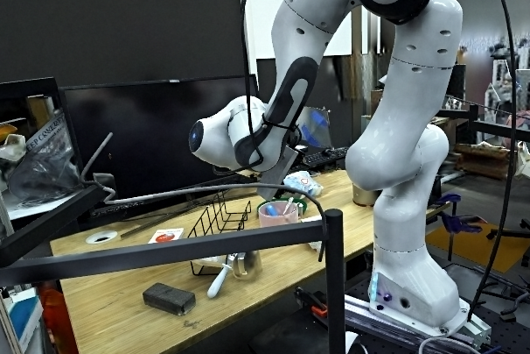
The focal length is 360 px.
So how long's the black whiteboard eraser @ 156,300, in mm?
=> It's about 131 millimetres long.
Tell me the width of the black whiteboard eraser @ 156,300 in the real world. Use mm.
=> Looks like 55 millimetres.
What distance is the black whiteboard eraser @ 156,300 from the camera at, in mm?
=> Around 839 millimetres.
